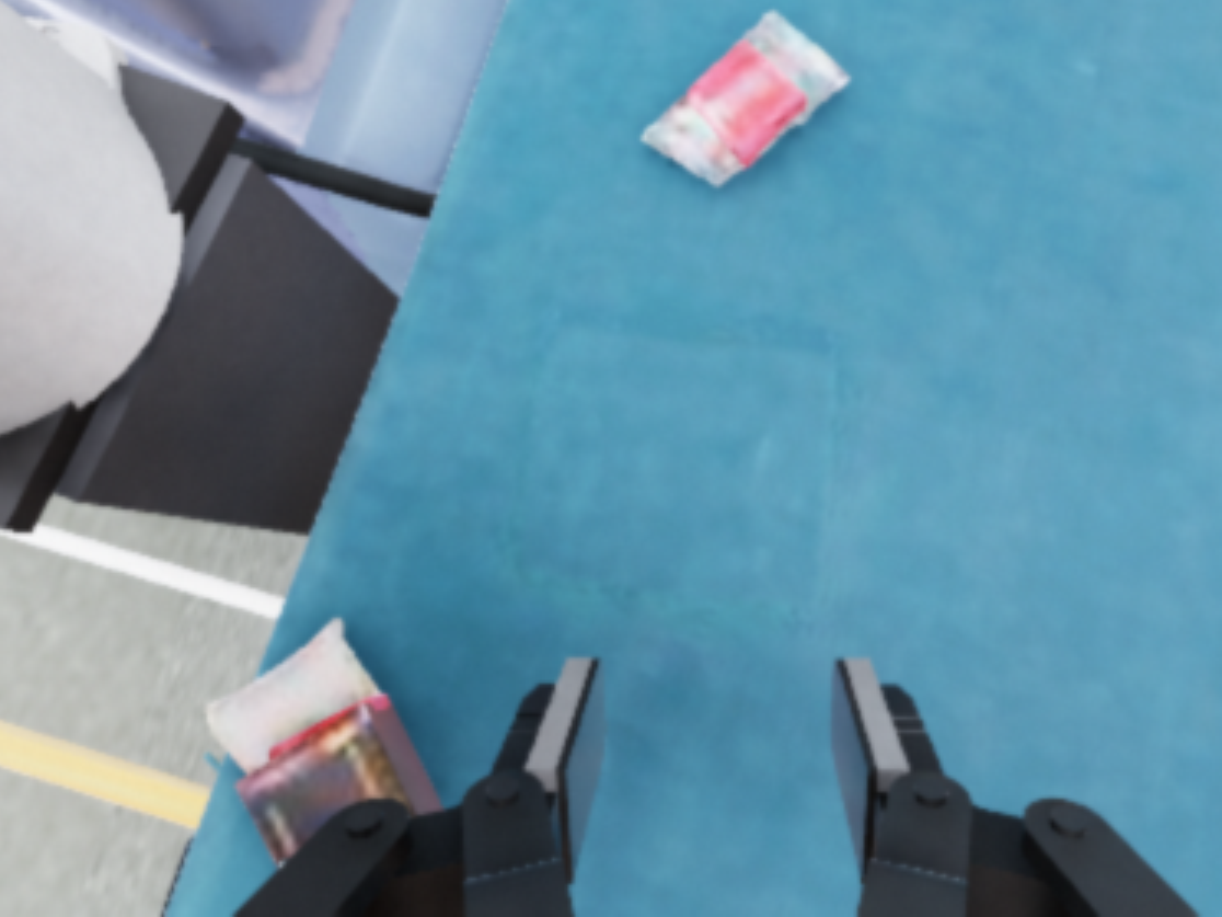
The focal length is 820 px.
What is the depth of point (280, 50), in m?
0.46
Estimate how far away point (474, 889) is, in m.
0.10
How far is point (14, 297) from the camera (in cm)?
25.1
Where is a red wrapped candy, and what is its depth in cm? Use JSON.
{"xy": [750, 103], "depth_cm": 30.4}
